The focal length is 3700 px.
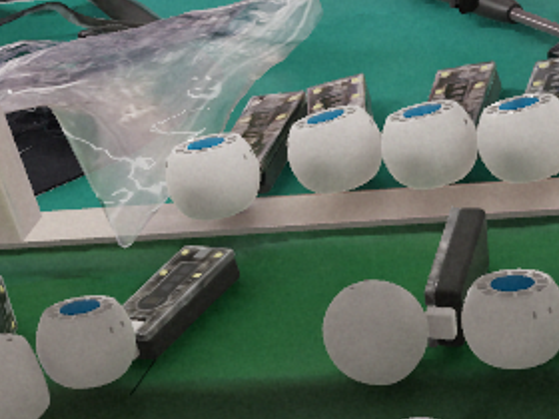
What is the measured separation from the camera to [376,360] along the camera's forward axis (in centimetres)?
228.1

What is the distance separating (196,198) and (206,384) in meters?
0.17

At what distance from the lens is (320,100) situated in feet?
8.61

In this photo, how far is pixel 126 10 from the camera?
290.0 cm

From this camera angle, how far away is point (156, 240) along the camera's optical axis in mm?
2583

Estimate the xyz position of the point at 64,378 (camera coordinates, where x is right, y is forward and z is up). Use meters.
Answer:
(-0.138, 2.382, -0.109)

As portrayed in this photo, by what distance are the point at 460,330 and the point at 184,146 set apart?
1.035ft

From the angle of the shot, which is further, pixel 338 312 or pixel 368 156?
pixel 368 156

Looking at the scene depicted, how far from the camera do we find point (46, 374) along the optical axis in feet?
8.07

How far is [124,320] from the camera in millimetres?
2389

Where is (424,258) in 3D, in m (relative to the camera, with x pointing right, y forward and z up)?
(0.096, 2.447, -0.032)

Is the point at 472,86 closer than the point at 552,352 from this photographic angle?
No

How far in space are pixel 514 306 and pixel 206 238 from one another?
1.261 feet

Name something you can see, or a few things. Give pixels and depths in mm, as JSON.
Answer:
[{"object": "electronic gadget", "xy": [528, 142], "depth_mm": 2419}]

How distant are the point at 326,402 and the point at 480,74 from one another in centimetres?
35.8

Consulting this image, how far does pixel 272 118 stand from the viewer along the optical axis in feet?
8.59

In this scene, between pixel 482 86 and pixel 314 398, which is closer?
pixel 314 398

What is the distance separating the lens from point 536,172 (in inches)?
95.63
